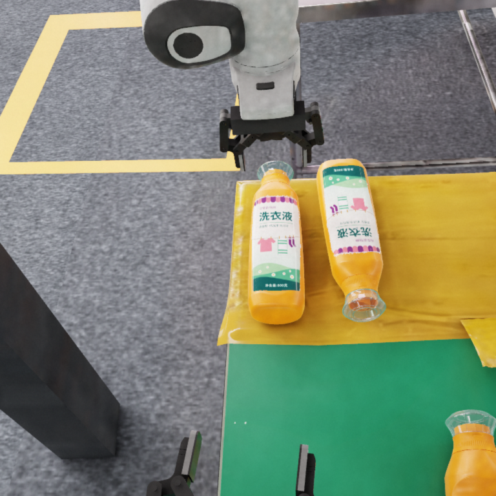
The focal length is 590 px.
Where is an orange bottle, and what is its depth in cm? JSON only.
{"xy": [275, 256], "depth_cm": 89.4}
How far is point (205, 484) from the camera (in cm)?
145.4
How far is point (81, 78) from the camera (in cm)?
243.9
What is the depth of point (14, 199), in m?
2.08
